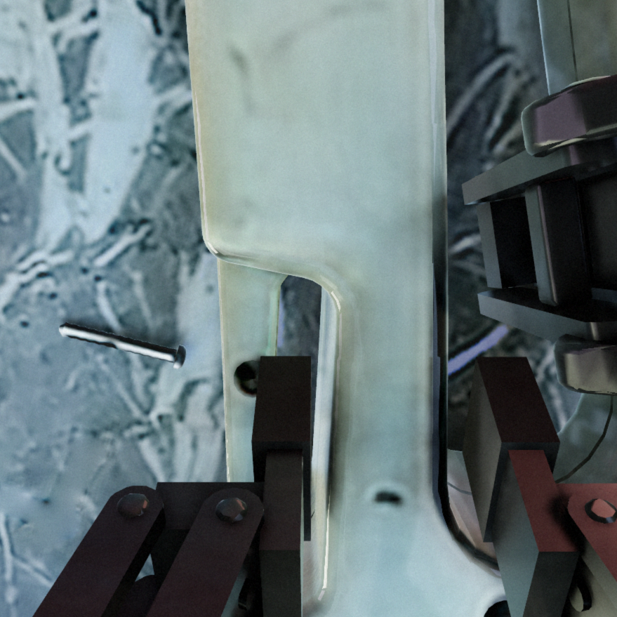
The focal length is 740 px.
**Which of pixel (247, 400) and pixel (294, 568) is at the front, depth-wise? Reply in plain English.**
Of pixel (247, 400) and pixel (294, 568), the one in front from the camera's view is pixel (294, 568).

**Which of pixel (349, 571) and pixel (231, 516) is at the front, depth-wise? Reply in plain English.**
Of pixel (349, 571) and pixel (231, 516), the one in front from the camera's view is pixel (231, 516).

**does pixel (502, 521) sit further than 0.04 m away from the lens
(yes/no)**
yes

**What's the as-the-crow-flies distance from pixel (294, 568) to pixel (559, 494), in meters? Reply in plain English.**
Going straight from pixel (294, 568) to pixel (559, 494) covers 0.030 m.

